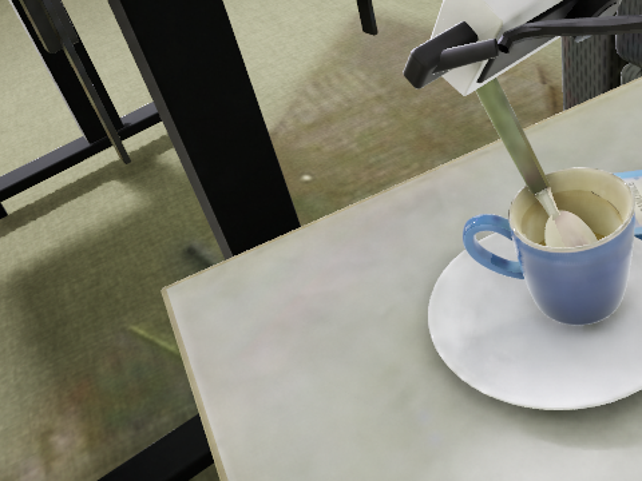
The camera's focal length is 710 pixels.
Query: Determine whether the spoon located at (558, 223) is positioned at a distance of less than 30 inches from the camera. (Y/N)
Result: Y
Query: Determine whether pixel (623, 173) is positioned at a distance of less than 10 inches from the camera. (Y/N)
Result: N
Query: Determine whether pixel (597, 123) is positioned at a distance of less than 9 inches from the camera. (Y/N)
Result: N
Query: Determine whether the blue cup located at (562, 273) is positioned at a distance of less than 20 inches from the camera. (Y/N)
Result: Y
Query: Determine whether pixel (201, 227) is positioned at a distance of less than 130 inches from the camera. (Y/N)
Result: Y
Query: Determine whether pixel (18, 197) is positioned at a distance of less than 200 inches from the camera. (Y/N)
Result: Y
